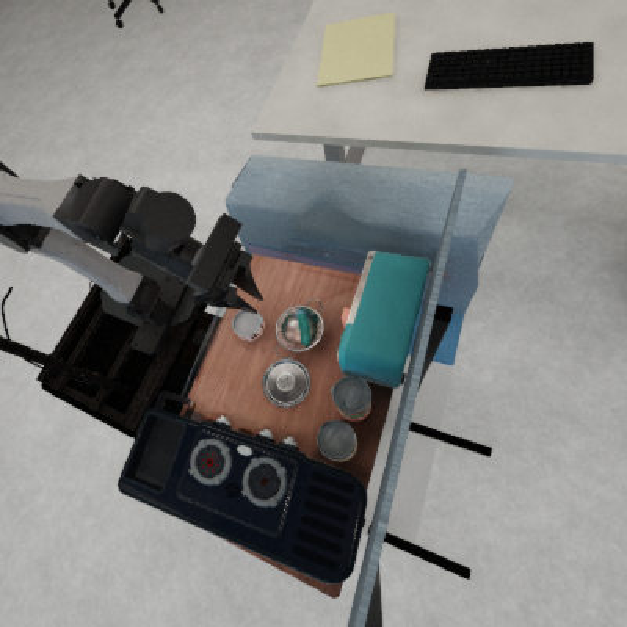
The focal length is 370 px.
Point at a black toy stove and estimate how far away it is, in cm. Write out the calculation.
Pixel: (287, 485)
Endpoints: (135, 437), (360, 537)
Apparent size = √((360 − 135)² + (537 − 437)²) = 246 px
Physical size ≈ 45.9 cm
Distance = focal length × physical size ÷ apparent size = 370 × 45.9 ÷ 246 = 69.0 cm
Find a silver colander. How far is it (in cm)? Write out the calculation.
Pixel: (292, 331)
Endpoints: (275, 335), (322, 321)
Apparent size = √((322 − 275)² + (335 − 321)²) = 49 px
Physical size ≈ 10.0 cm
Distance = focal length × physical size ÷ apparent size = 370 × 10.0 ÷ 49 = 75.5 cm
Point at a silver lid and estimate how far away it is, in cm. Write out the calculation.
Pixel: (295, 376)
Endpoints: (262, 383), (309, 383)
Apparent size = 309 − 262 = 47 px
Physical size ≈ 9.9 cm
Distance = focal length × physical size ÷ apparent size = 370 × 9.9 ÷ 47 = 77.9 cm
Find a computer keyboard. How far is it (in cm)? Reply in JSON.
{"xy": [580, 65], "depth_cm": 87.6}
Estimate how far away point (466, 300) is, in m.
0.903
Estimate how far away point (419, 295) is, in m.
0.613
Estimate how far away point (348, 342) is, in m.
0.610
